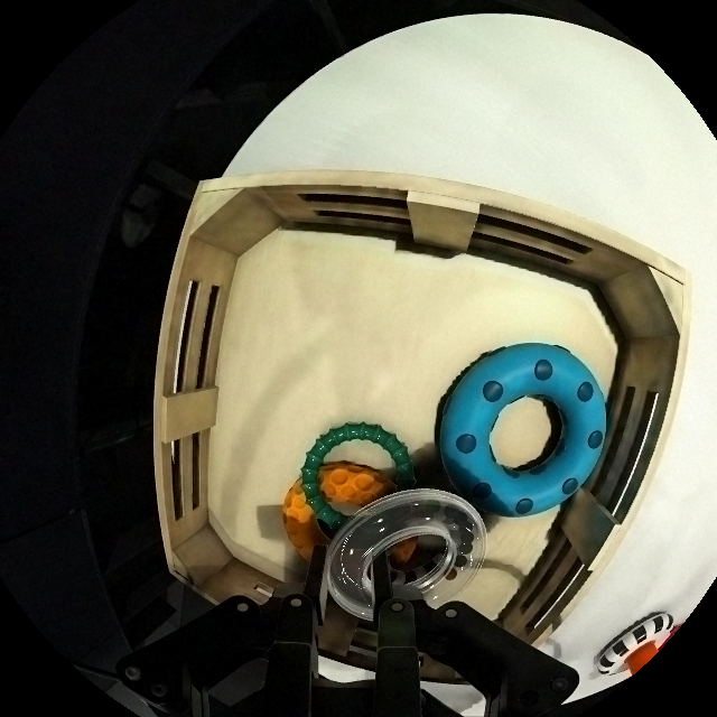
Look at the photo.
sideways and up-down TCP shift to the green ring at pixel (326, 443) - left: 1.3 centimeters; up: 5.2 centimeters
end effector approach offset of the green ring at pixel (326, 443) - 3.7 centimeters
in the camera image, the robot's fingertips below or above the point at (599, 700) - above
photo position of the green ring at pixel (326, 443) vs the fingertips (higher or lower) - higher
